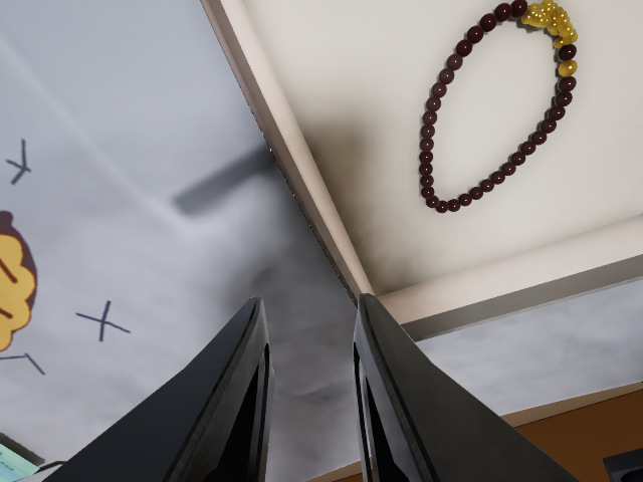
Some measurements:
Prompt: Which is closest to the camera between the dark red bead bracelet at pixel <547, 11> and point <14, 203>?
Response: The dark red bead bracelet at pixel <547, 11>, I think.

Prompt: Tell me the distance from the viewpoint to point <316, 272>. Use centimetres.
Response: Maybe 18.1 cm.

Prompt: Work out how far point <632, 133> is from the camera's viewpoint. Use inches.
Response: It's about 5.6 in away.

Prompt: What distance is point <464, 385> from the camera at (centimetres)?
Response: 25.0 cm or so.

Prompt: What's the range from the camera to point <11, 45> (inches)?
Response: Around 5.5 in.

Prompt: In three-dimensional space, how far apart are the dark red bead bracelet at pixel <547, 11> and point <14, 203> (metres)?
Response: My estimate is 0.224 m.

